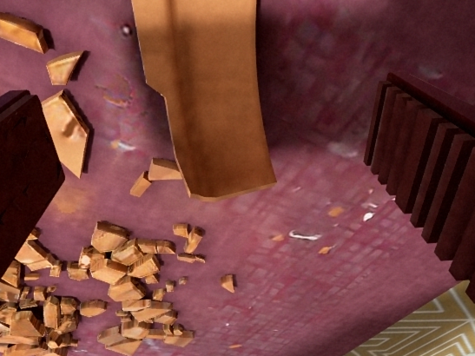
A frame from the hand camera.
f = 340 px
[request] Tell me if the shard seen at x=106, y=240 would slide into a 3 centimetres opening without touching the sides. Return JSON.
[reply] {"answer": true}
